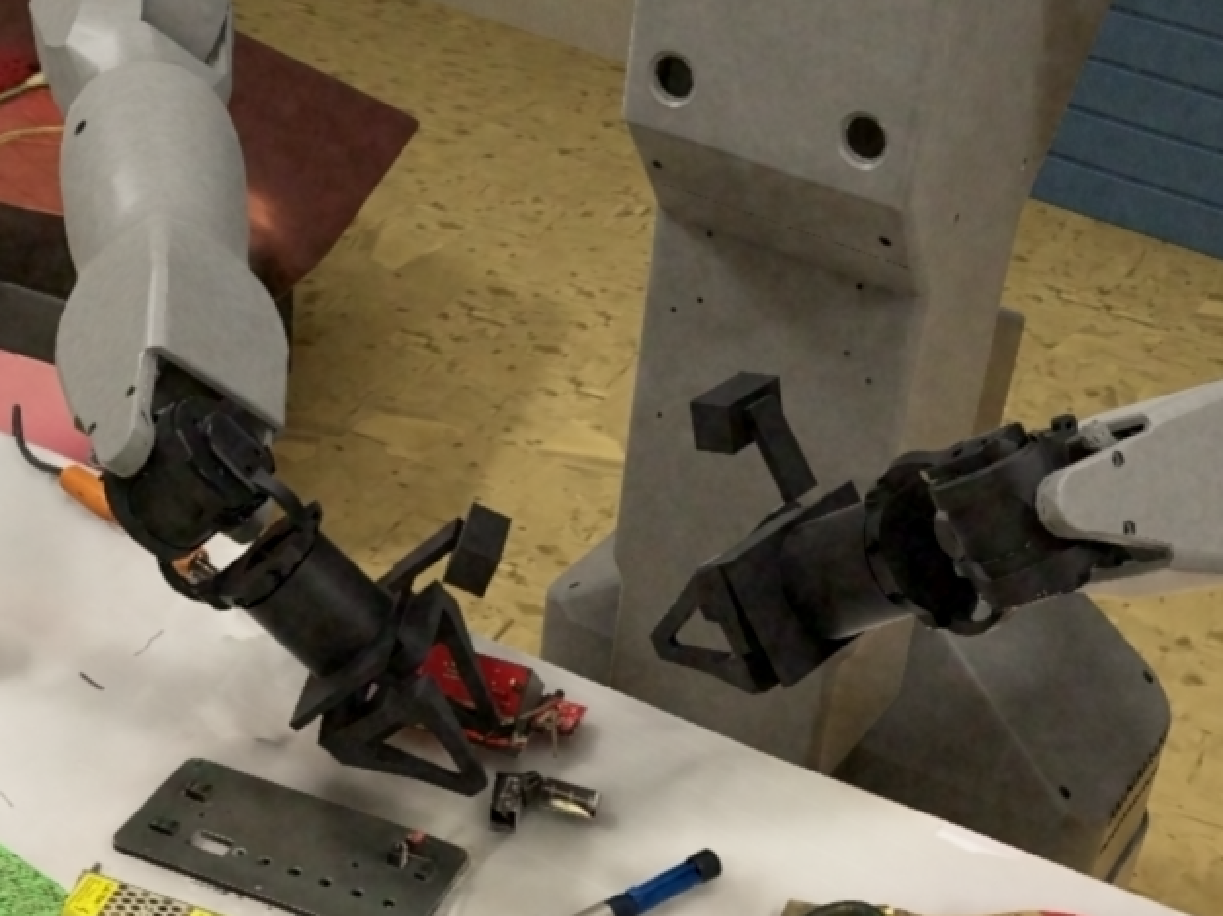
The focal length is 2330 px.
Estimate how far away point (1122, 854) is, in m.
1.85
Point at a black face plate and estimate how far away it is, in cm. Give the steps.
Position in the image: (225, 805)
Edges: (145, 800), (441, 902)
Size in pixels = √((441 - 145)² + (902 - 800)²) = 313 px
Actual size ≈ 17.3 cm
Distance = focal length × actual size / size in pixels = 2330 × 17.3 / 313 = 128.8 cm
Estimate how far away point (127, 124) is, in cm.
129.7
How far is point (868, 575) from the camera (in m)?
1.04
